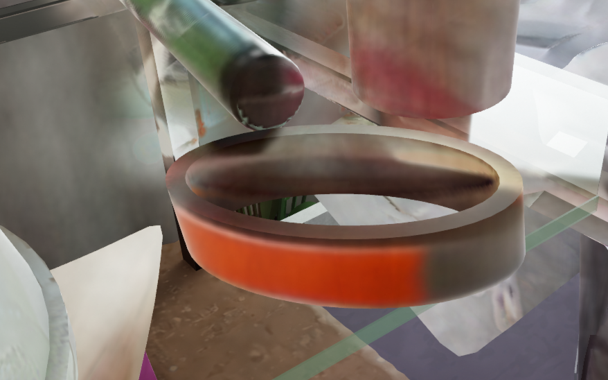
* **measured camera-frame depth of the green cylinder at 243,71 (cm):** 18
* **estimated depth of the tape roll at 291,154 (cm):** 16
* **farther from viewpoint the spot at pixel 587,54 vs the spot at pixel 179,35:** spot at pixel 587,54
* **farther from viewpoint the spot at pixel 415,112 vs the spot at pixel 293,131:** spot at pixel 415,112
